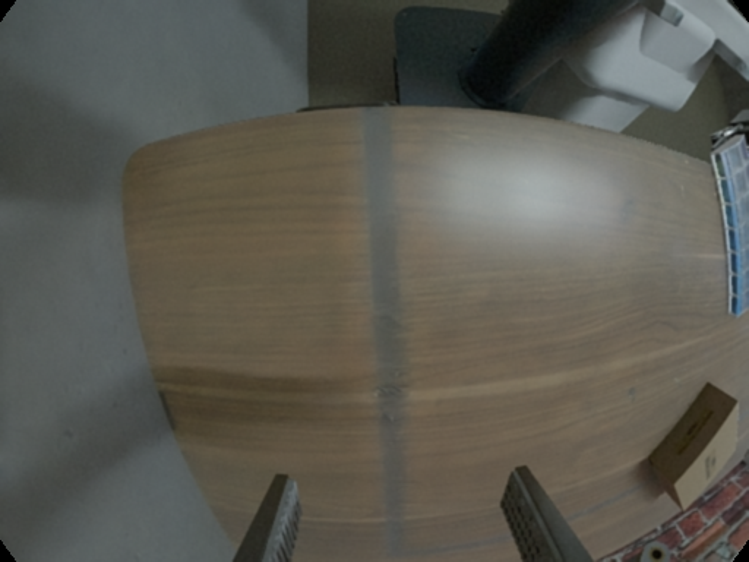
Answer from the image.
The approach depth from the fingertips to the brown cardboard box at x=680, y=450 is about 0.090 meters.
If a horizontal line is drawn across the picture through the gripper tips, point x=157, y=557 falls below it.
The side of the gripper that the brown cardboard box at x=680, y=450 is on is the right.
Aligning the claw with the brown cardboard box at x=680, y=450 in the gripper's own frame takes 0.405 meters right and 0.167 meters down.
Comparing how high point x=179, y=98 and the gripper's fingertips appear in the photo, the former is higher.
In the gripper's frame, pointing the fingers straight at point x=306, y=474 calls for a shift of 0.077 meters left and 0.130 meters down.
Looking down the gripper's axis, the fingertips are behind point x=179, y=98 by 0.218 meters.
